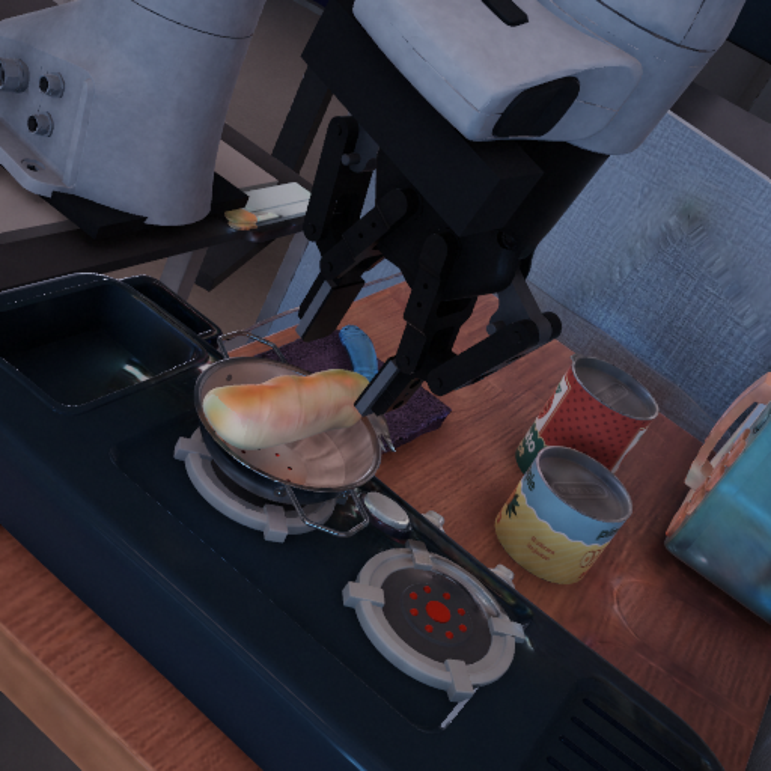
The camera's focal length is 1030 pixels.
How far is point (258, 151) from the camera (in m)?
0.98
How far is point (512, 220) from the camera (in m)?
0.39
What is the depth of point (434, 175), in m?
0.34
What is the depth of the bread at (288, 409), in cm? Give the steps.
True span ≈ 3.1 cm
Edge pixels: (282, 376), (294, 441)
Apparent span = √((294 − 282)² + (441 − 376)²) = 66 px
Depth = focal length × true span ÷ apparent span = 1030 × 3.1 ÷ 66 = 48.4 cm
